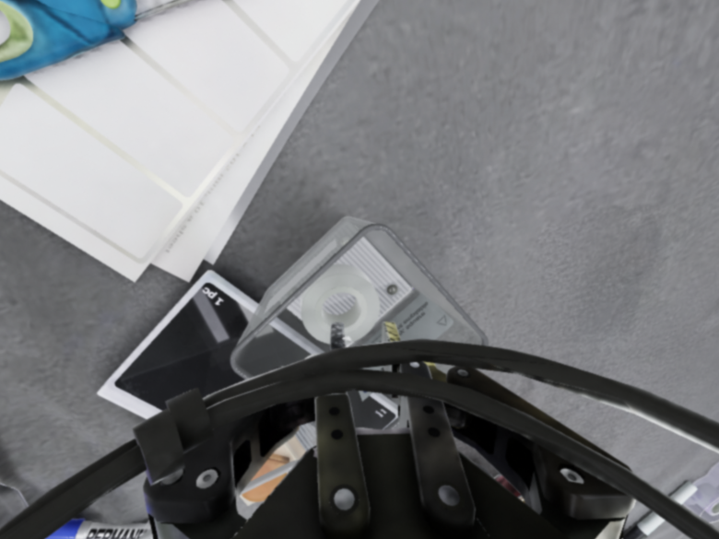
Distance of the blue marker at (134,533) from the lens? In centimeters, please.
25.7 cm
What's the depth to the scissors at (53,11)? In centimeters, please.
12.3 cm
Determine whether the point at (34,178) is positioned at a distance of less than 9 cm from the camera. (yes/no)
no
Is it the point at (359,497) or the point at (492,53) that's closer to the camera?
the point at (359,497)
What is the Euclidean distance between the scissors at (53,11) and the blue marker at (134,533)? In centimeters, please.
36.9 cm
I'd like the distance from the camera to the point at (537,323). In centimeters, please.
28.0 cm
How far does the point at (447,505) lie from the point of view of this shot? In centimeters, please.
7.6 cm
